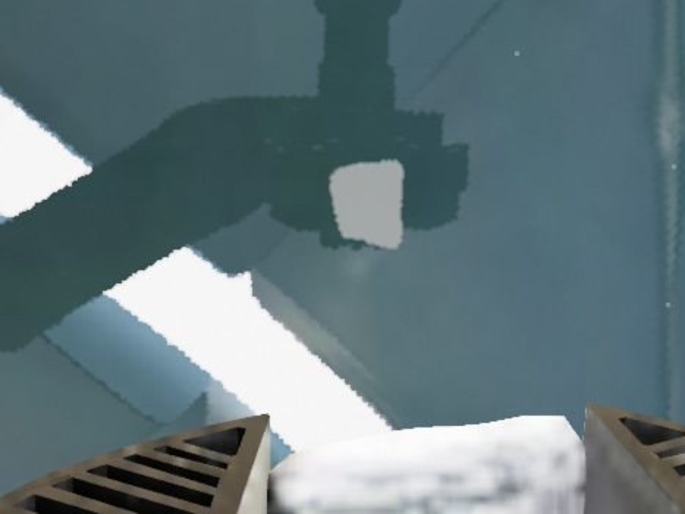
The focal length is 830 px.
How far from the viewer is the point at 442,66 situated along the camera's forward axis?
0.179m

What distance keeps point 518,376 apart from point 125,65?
112mm

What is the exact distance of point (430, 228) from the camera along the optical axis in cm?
18.6

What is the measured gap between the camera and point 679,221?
18.6 centimetres

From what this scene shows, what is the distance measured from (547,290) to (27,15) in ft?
0.417

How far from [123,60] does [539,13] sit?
8.8 cm

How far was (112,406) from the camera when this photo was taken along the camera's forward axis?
0.194 metres

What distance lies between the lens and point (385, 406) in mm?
195

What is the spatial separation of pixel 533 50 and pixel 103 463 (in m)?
0.145

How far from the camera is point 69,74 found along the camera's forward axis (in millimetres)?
179

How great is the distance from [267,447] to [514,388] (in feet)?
0.447

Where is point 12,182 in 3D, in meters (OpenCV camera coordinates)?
(-0.073, -0.016, 0.184)

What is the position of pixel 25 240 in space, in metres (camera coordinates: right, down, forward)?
(-0.071, -0.004, 0.186)

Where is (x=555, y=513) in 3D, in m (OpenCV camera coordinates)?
(0.017, 0.021, 0.066)

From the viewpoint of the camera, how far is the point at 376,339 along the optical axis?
19.1cm

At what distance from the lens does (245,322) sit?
19.0 cm

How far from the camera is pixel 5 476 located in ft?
0.650
